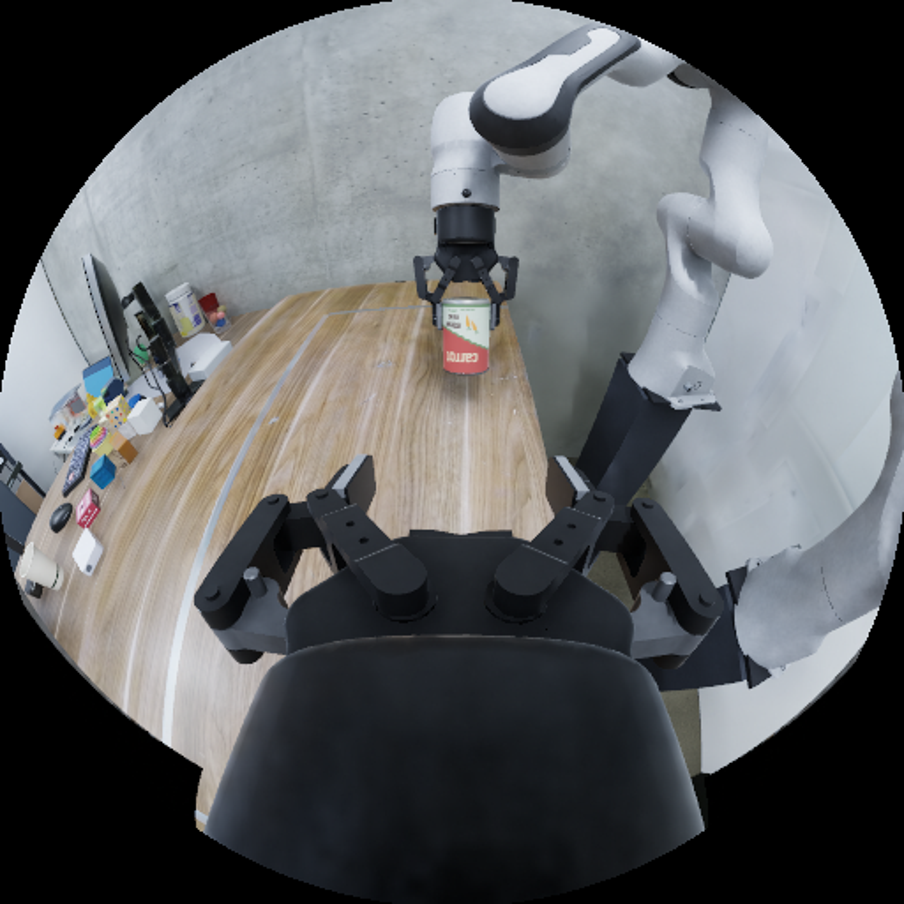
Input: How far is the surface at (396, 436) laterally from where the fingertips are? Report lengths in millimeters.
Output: left: 92 mm
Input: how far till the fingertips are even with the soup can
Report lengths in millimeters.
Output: 273 mm
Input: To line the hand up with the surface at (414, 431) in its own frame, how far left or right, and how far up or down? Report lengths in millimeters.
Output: left: 67 mm, down: 78 mm
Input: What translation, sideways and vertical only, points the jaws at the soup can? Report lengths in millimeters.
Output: left: 1 mm, up: 63 mm
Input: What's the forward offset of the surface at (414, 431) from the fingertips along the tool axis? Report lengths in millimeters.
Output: 289 mm
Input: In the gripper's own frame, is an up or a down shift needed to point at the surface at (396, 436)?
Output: down
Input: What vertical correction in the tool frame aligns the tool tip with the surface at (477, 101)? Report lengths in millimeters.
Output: up: 310 mm
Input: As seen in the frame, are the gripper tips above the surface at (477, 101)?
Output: no
